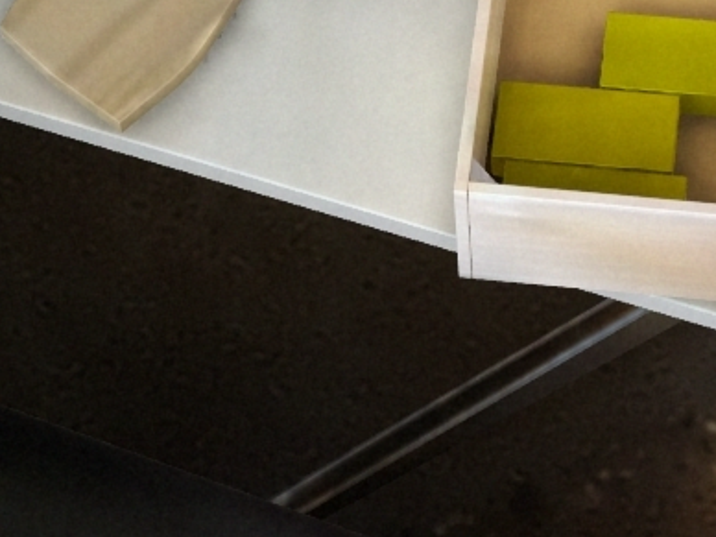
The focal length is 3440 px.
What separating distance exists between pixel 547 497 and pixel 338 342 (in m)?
0.150

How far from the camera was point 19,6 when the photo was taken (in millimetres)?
1185

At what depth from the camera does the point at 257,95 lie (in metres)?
1.175

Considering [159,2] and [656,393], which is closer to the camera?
[159,2]

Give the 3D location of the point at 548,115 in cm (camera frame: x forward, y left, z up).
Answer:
(114.1, -6.3, 5.1)

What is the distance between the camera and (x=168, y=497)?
1.386 metres

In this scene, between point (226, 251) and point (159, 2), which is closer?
point (159, 2)

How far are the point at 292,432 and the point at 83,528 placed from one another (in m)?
0.540

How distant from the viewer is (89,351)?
1944mm

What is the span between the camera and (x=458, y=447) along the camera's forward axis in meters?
1.907

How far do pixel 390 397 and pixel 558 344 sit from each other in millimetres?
146

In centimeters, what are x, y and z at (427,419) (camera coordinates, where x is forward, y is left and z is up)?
(181.2, -3.6, -8.0)

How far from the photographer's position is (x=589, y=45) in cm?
116.9

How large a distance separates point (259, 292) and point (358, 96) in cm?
78.8

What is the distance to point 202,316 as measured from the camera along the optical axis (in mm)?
1950

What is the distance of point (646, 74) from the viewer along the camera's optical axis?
1146mm
